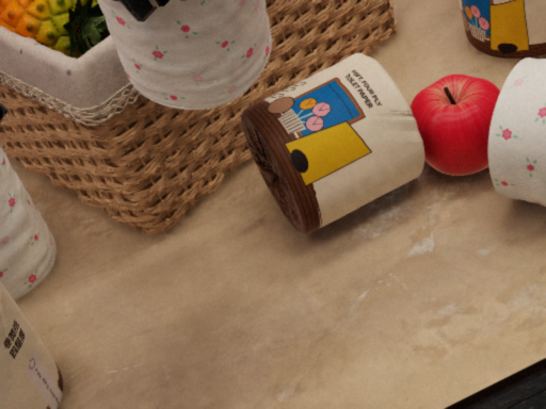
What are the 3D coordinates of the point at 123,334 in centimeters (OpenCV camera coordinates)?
(-11.9, 10.4, 78.8)

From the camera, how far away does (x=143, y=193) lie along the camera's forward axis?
835 mm

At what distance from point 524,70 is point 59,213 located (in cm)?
44.7

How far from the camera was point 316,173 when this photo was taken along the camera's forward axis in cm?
74.7

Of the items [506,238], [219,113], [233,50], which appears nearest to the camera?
[233,50]

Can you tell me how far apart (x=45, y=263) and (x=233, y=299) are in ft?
0.606

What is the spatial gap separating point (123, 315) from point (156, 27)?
0.915ft

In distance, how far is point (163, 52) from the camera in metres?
0.640

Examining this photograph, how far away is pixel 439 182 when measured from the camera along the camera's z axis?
2.685ft

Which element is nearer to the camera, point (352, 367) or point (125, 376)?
point (352, 367)

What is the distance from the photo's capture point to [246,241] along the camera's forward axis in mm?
829

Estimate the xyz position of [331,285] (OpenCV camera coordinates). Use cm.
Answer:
(4.5, 6.3, 76.6)

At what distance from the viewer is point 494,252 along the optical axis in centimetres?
74.6

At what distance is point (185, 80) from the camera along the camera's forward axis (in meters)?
0.662

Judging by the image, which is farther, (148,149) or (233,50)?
(148,149)

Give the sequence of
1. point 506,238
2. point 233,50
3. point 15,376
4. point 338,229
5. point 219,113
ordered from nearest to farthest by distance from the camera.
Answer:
point 233,50 < point 15,376 < point 506,238 < point 338,229 < point 219,113

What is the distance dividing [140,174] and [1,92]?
181 millimetres

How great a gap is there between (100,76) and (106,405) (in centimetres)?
25.1

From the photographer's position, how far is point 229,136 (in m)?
0.880

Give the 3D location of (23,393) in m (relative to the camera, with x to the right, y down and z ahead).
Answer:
(-0.178, 0.136, 0.709)

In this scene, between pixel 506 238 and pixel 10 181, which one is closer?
pixel 506 238

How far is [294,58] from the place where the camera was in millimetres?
902

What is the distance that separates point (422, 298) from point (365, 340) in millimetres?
54
